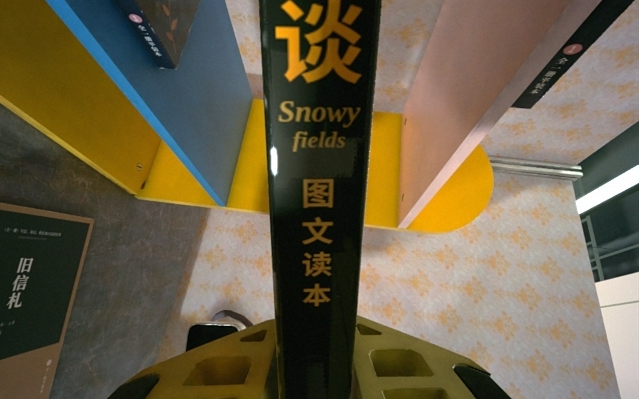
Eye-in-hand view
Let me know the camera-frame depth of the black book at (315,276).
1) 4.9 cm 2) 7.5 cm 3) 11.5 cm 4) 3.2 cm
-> 1) 4.9 cm
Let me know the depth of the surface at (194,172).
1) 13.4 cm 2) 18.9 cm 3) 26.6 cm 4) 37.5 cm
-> 4) 37.5 cm
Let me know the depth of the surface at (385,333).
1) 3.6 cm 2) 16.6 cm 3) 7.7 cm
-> 3) 7.7 cm
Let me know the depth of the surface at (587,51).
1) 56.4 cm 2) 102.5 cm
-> 1) 56.4 cm
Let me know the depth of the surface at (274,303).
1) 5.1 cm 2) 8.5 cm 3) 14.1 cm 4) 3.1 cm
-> 1) 5.1 cm
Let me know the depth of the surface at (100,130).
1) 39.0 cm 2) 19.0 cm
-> 1) 39.0 cm
